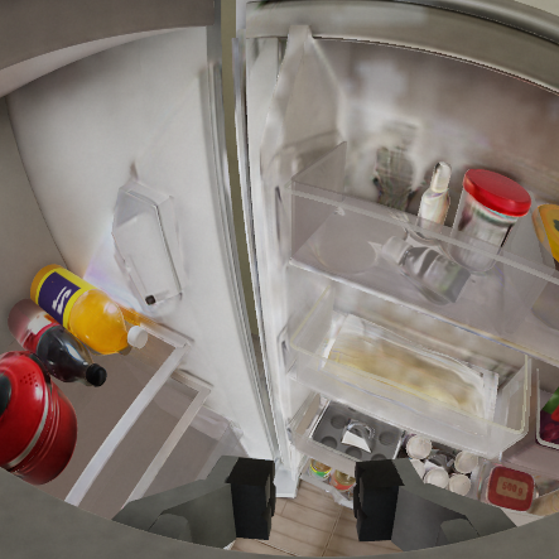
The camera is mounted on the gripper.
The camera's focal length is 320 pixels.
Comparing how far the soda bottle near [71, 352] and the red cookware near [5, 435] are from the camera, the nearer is the red cookware.
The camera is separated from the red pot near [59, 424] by 12 in.
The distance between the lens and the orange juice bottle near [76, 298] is 17 in.
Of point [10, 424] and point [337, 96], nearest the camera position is point [337, 96].
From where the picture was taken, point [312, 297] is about 13 in away.
